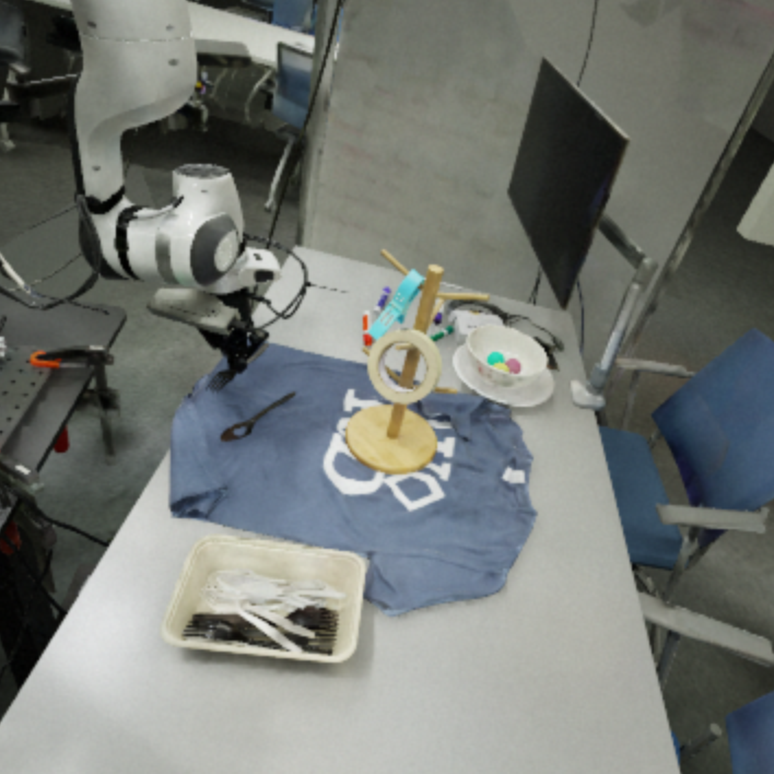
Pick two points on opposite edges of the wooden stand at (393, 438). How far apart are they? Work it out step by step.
Physical span ≈ 16.3 cm
Edges: (345, 438), (436, 438)
Span in the image = 436 - 345 = 91 px
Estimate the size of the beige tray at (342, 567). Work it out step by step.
Physical span ≈ 22.1 cm
Edges: (175, 587), (360, 610)
Span in the image = sqrt((360 - 175)^2 + (610 - 587)^2) = 186 px
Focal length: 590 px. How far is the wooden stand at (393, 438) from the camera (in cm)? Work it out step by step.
Distance from the camera = focal length * physical span / span in the image = 590 * 16.3 / 91 = 105.7 cm
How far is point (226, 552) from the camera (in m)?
0.77
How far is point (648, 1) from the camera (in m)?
1.67
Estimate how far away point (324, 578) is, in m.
0.80
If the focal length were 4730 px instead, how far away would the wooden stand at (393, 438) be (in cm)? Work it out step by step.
Distance from the camera = focal length * physical span / span in the image = 4730 * 16.3 / 91 = 847.2 cm
